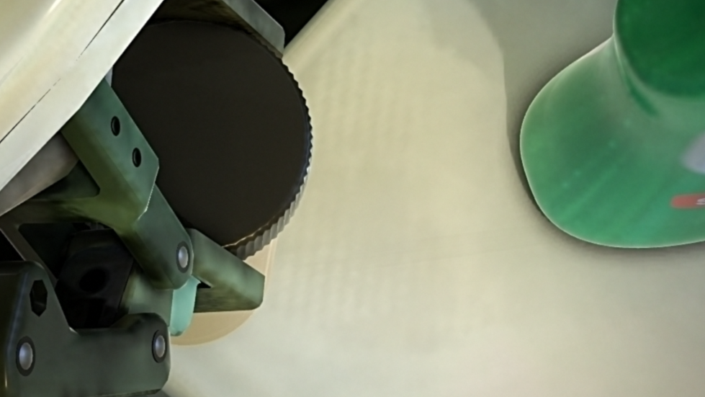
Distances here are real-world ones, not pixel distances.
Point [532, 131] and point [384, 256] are 5.0 cm apart.
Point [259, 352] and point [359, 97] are 7.4 cm apart.
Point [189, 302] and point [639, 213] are 18.7 cm apart.
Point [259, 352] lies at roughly 60.2 cm from the camera.
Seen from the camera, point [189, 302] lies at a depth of 43.4 cm.
